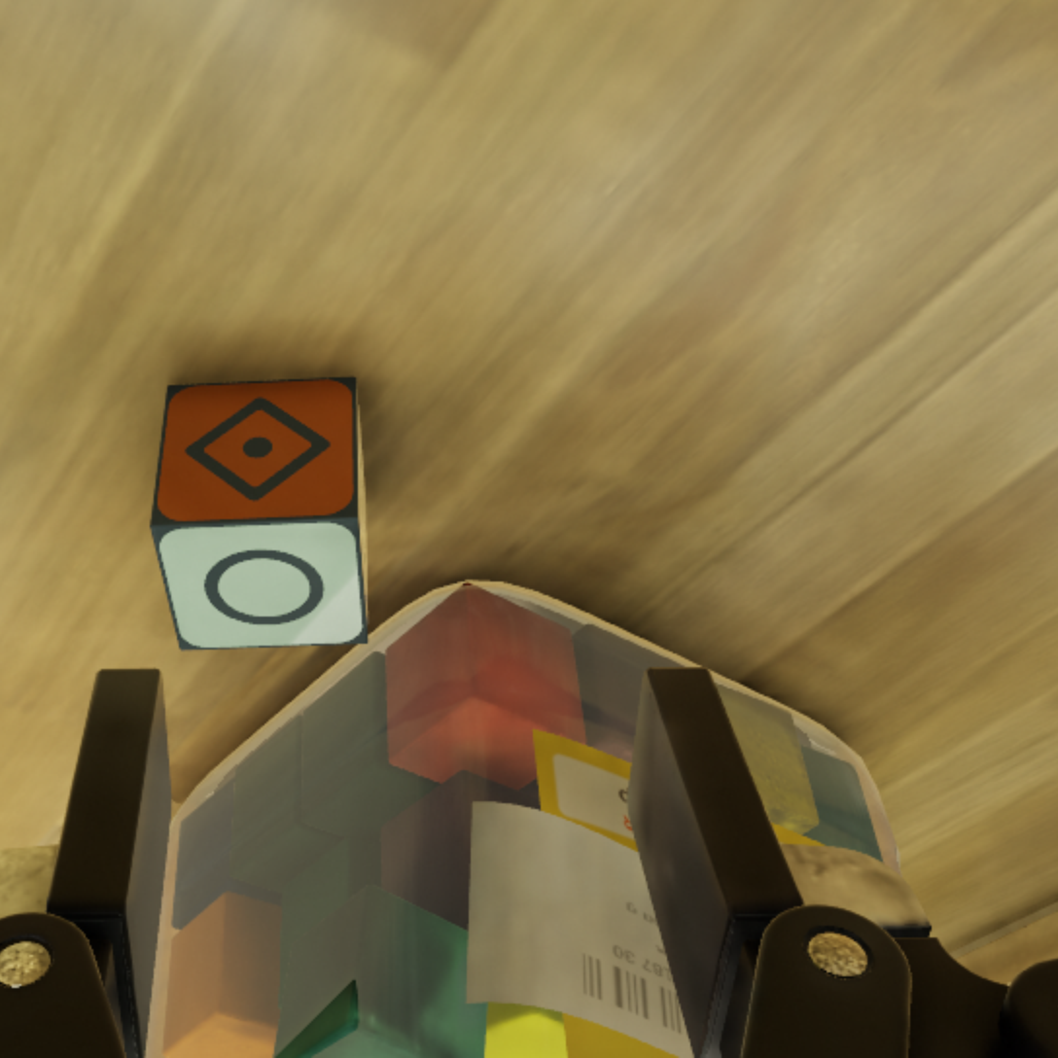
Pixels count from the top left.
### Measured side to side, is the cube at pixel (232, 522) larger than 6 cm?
no

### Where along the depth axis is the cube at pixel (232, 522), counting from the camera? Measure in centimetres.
19.4 cm

